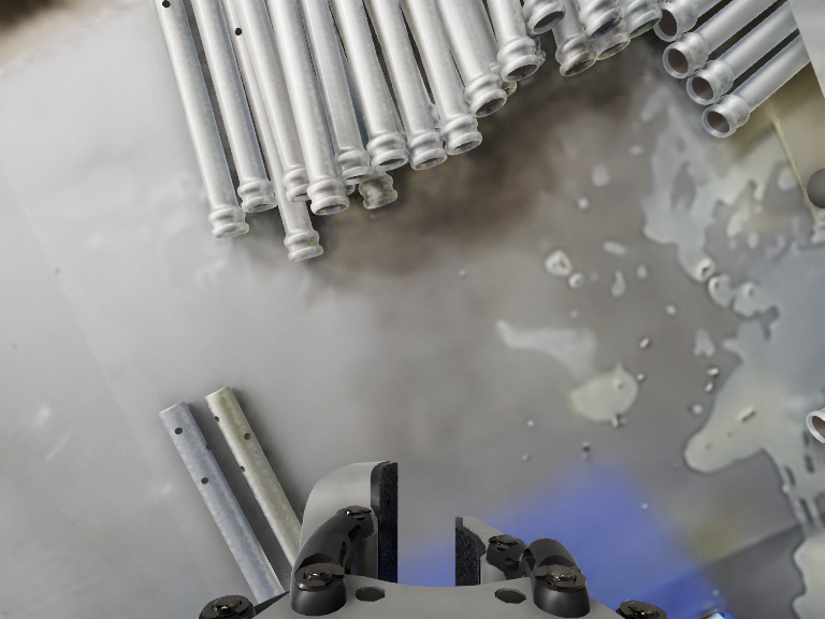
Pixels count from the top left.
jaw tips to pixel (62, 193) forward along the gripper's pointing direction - 20 mm
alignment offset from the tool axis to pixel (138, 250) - Left by 125 mm; up by 111 mm
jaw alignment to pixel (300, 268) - Left by 54 mm; up by 104 mm
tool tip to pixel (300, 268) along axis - 27 mm
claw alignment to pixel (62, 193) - Left by 156 mm; up by 135 mm
